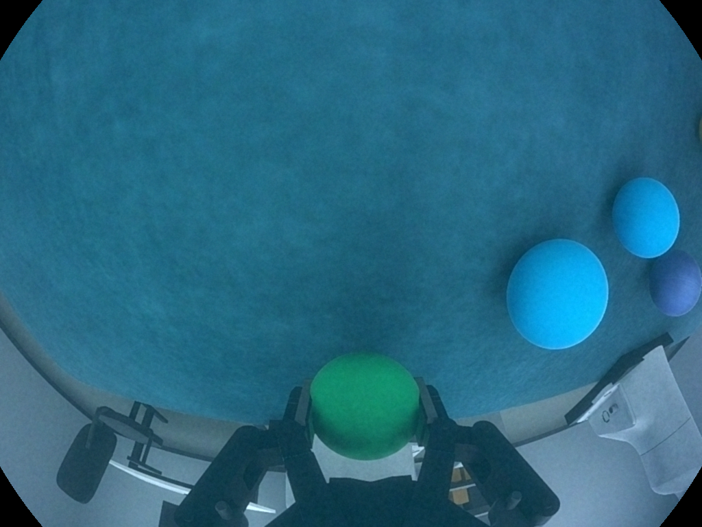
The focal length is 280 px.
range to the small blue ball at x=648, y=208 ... 8.8cm
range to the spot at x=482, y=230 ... 13.9cm
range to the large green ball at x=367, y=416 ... 11.2cm
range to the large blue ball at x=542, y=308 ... 11.0cm
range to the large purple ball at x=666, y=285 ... 13.1cm
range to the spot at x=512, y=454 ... 8.2cm
